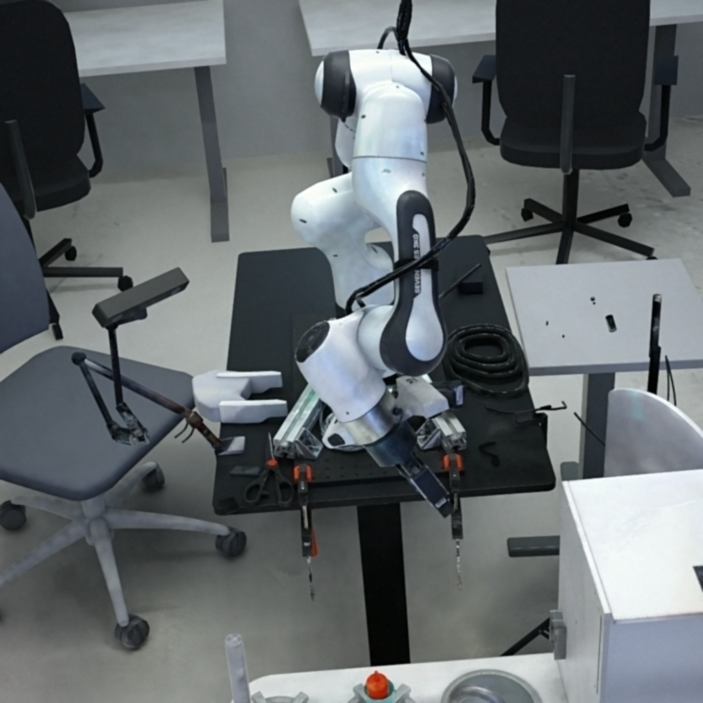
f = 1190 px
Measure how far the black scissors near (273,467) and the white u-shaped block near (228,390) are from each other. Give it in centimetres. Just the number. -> 24
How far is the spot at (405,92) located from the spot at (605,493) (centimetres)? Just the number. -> 68
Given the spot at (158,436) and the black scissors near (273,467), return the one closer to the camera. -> black scissors near (273,467)
